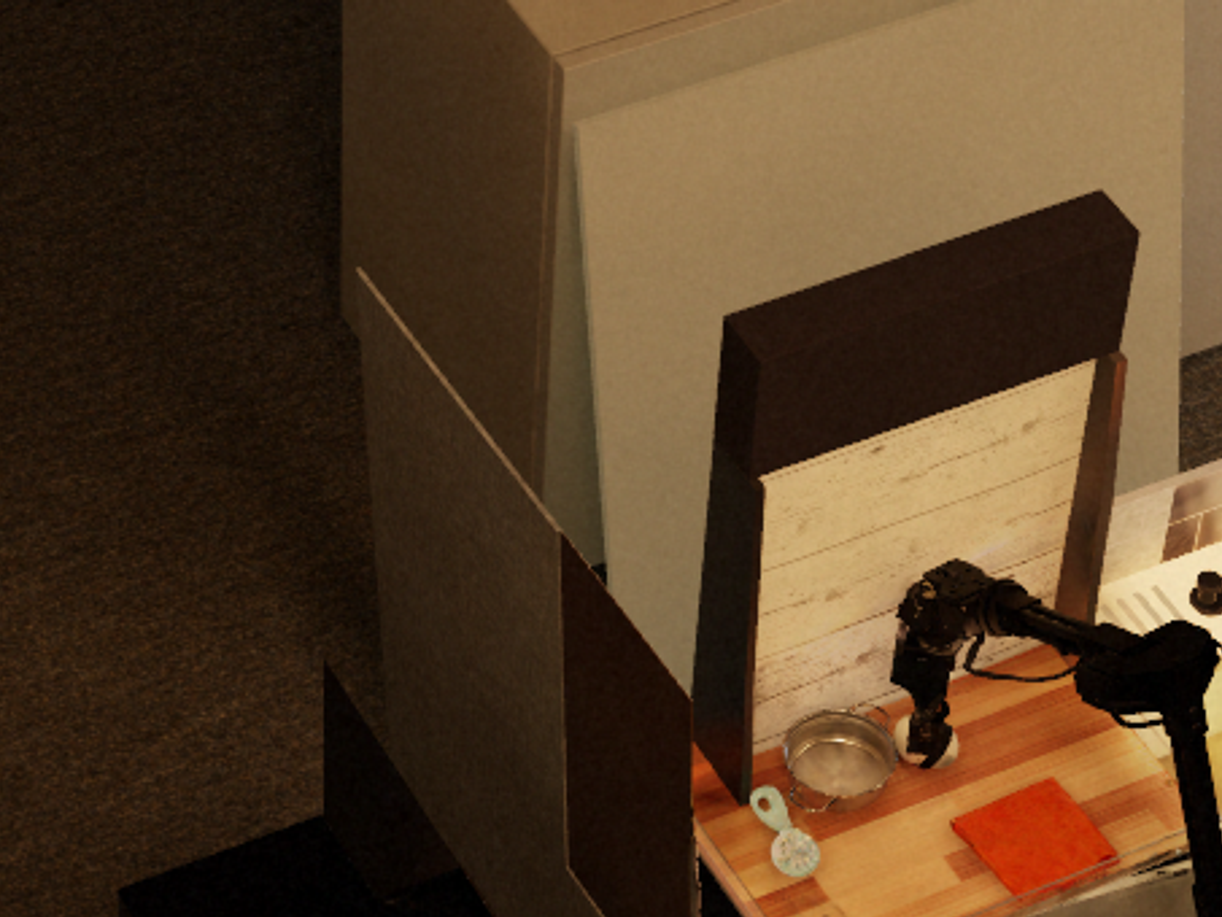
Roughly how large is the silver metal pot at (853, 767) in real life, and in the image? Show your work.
True span ≈ 9.3 cm
Edge pixels: (788, 768), (898, 751)
Apparent span = √((898 - 788)² + (768 - 751)²) = 111 px
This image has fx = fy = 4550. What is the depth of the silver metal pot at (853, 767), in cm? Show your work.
Distance from the camera = focal length · true span / apparent span = 4550 · 9.3 / 111 = 381.2 cm
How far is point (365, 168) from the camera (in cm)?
462.4
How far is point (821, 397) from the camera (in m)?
3.489
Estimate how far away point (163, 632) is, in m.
4.571
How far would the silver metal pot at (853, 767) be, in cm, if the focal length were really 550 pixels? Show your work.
Distance from the camera = focal length · true span / apparent span = 550 · 9.3 / 111 = 46.1 cm
